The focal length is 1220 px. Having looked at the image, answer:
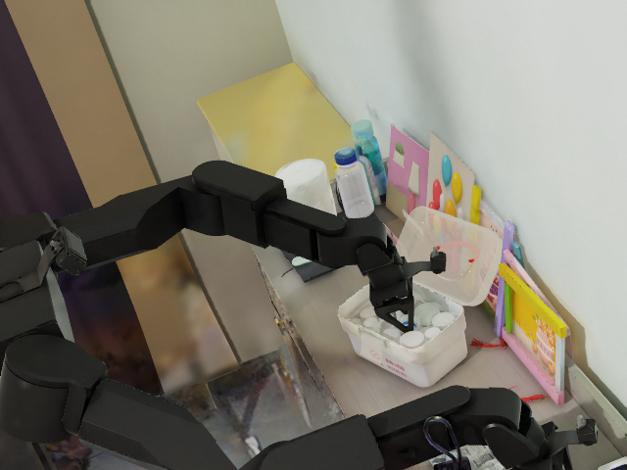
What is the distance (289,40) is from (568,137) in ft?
6.153

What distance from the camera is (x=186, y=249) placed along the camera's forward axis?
3648 millimetres

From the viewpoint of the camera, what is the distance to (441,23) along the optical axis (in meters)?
1.970

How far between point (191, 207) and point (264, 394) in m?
1.687

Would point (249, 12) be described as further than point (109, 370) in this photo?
No

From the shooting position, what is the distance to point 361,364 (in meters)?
2.143

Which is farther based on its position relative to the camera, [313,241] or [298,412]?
[298,412]

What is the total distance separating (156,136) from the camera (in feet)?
11.333

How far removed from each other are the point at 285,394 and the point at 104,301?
0.614 meters

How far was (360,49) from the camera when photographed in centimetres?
260.6

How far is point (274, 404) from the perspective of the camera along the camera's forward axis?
12.044ft

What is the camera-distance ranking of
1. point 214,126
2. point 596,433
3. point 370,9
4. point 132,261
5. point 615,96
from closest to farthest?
point 615,96 < point 596,433 < point 370,9 < point 214,126 < point 132,261

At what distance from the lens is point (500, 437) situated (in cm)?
166.7

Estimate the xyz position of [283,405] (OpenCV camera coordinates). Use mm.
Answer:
(-90, 513, 3656)

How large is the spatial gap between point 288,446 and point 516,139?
58.4cm

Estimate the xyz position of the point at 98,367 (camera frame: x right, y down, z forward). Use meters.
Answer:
(-0.298, 0.184, 1.686)

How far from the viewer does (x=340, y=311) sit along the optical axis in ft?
7.019

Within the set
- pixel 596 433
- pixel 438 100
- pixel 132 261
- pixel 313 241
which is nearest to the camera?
pixel 596 433

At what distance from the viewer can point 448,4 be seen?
74.72 inches

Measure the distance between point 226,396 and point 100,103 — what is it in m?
1.013

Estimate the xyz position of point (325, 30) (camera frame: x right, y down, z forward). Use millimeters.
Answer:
(29, -482, 2876)

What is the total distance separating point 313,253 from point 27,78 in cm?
152.3

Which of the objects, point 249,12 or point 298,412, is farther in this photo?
point 298,412
